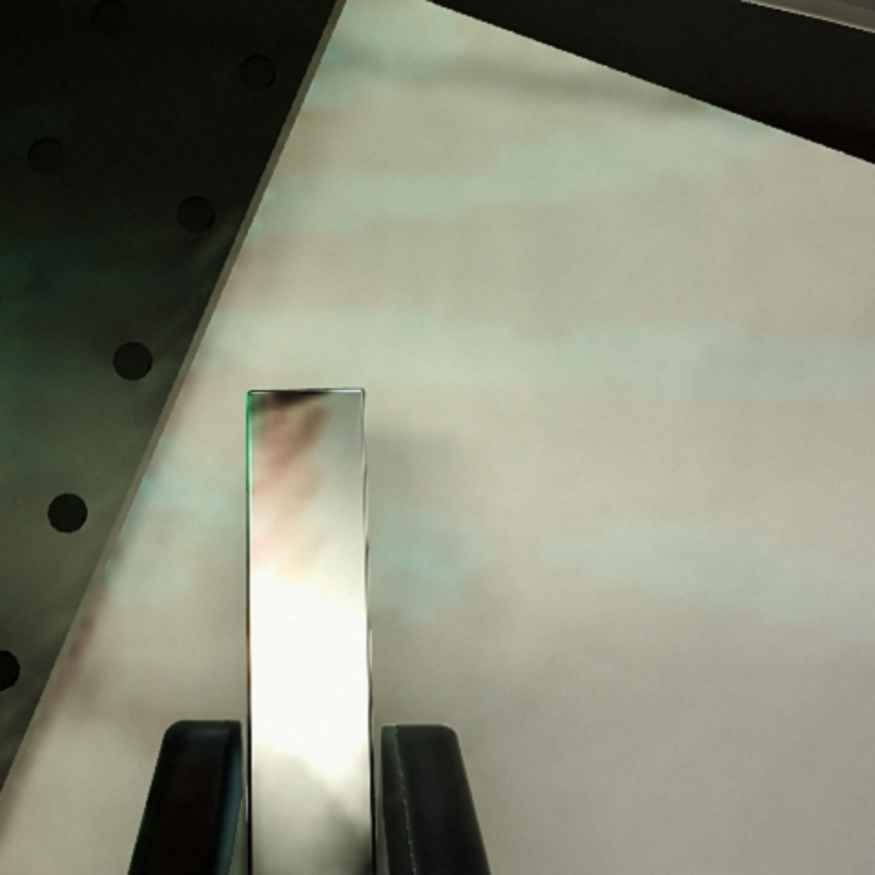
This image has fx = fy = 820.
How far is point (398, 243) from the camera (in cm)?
13.4
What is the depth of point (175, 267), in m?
0.13
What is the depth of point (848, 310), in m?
0.13
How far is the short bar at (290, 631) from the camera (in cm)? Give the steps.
Actual size ≈ 1.3 cm
Endpoints: (246, 632), (371, 631)
Apparent size = sqrt((371 - 246)^2 + (632 - 631)^2) = 125 px
Distance = focal length * actual size / apparent size = 820 * 1.3 / 125 = 8.5 cm
